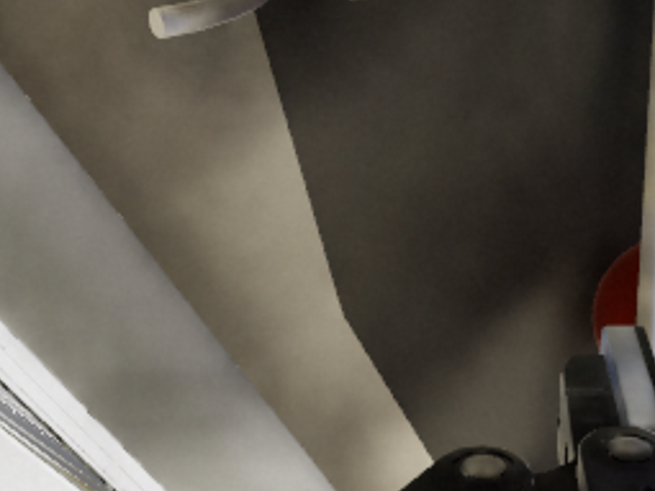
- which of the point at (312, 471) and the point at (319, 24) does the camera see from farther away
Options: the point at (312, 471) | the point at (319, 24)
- the point at (319, 24)
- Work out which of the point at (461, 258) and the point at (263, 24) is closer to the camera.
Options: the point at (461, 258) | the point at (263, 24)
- the point at (263, 24)
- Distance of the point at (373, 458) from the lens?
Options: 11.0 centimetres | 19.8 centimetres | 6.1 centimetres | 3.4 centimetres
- 19.8 centimetres
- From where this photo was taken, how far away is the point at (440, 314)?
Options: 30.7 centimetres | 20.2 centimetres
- 20.2 centimetres
